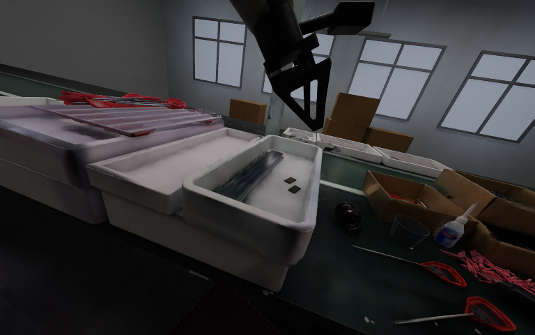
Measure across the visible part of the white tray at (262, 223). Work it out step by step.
Physical size ≈ 17.0 cm
Edge pixels: (203, 168), (316, 212)
Apparent size = sqrt((316 - 203)^2 + (212 - 168)^2) = 121 px
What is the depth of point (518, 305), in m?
0.275
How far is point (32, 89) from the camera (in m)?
1.133
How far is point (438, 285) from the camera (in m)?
0.297
